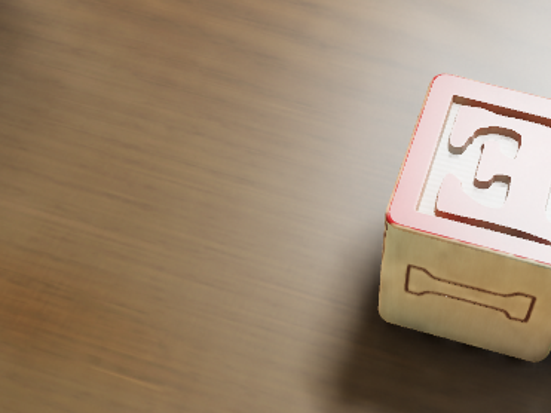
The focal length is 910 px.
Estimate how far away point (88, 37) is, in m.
0.183
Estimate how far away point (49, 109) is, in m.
0.174
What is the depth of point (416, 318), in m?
0.151
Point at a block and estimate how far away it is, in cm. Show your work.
Pixel: (525, 187)
Edge pixels: (461, 342), (524, 92)
Span in pixels = sqrt((524 - 461)^2 + (342 - 92)^2) = 258 px
Actual span: about 4.1 cm
Distance = focal length * actual span / span in pixels = 910 * 4.1 / 258 = 14.5 cm
